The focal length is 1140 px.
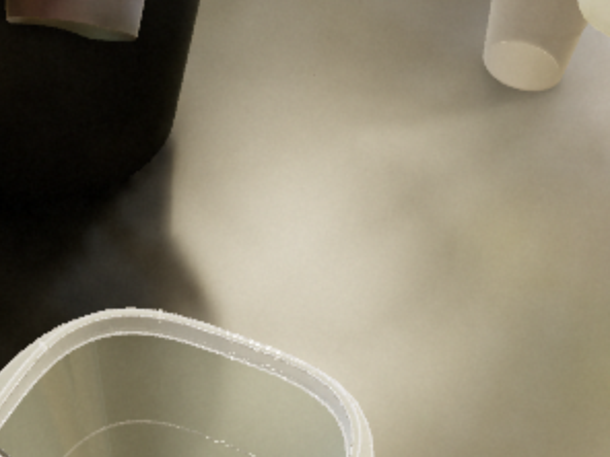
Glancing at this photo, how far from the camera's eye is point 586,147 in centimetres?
77.0

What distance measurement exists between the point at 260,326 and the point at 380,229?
0.349 ft

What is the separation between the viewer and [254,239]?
26.92 inches

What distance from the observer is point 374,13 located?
2.784ft

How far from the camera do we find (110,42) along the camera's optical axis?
600 millimetres

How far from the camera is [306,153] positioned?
0.739 m

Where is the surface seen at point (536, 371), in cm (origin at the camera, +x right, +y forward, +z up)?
(13.1, 63.3, -8.1)

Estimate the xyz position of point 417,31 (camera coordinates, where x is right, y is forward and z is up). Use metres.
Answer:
(0.083, 0.839, 0.143)

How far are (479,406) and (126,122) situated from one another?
0.253 metres

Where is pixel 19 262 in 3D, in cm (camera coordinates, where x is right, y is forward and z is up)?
(-15.6, 65.7, -1.9)

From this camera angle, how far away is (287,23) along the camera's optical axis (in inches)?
32.65

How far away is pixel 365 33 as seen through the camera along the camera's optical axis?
83.1 cm

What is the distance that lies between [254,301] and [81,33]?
6.77 inches

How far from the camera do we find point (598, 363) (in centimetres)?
64.1

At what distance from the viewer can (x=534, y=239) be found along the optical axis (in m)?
0.704
